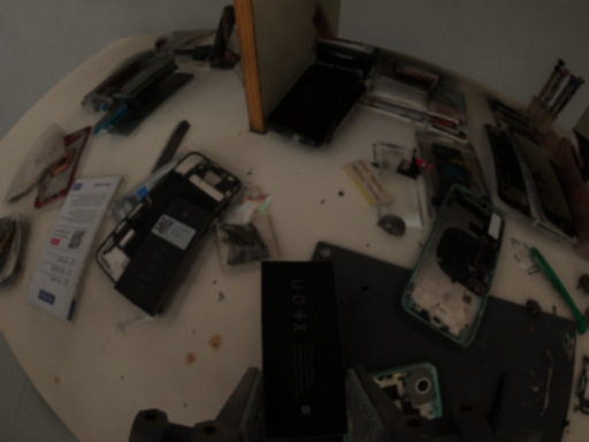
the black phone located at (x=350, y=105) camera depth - 11.9 inches.
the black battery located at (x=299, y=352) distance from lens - 5.0 inches.
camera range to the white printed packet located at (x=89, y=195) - 9.5 inches.
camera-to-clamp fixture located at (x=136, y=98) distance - 11.3 inches.
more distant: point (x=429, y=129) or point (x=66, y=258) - Point (x=429, y=129).
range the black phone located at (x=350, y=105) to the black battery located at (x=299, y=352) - 11.2 inches.
